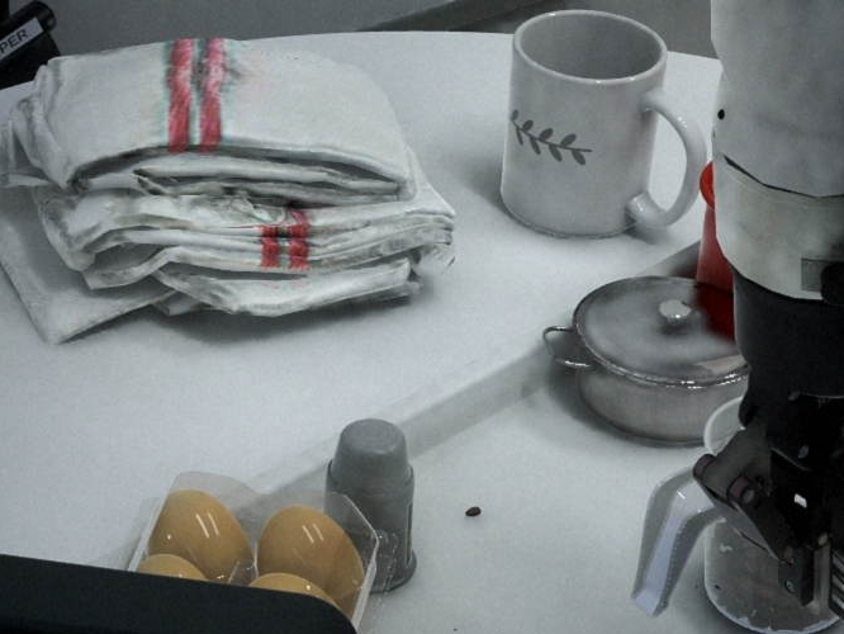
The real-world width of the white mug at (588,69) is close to 0.3 ft.
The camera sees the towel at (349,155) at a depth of 4.9 ft.
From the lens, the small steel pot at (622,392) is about 4.6 ft away.
